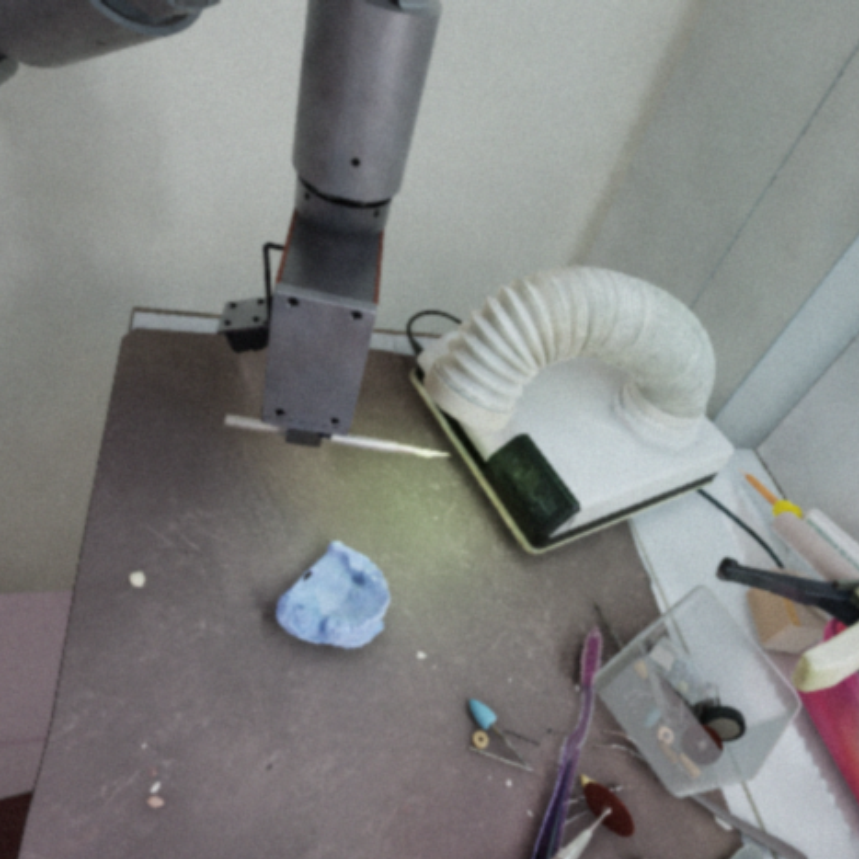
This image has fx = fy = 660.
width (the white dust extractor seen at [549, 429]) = 19.9cm
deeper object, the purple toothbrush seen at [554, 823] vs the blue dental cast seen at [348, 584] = the blue dental cast
